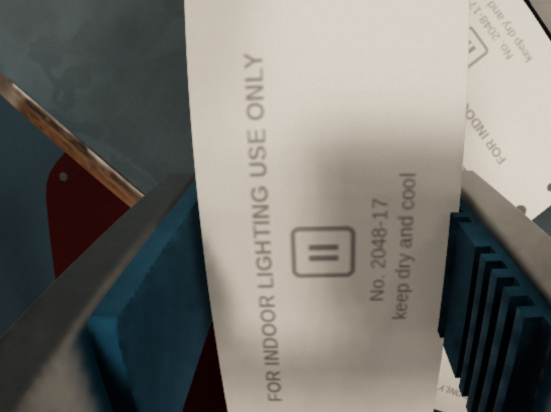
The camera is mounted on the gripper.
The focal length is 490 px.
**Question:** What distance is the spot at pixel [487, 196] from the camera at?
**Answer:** 67 millimetres

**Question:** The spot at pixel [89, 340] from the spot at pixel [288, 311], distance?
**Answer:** 37 millimetres

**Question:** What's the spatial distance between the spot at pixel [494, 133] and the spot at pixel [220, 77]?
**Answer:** 76 millimetres

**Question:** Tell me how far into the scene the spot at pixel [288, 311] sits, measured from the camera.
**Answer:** 73 millimetres

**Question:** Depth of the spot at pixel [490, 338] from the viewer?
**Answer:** 49 millimetres

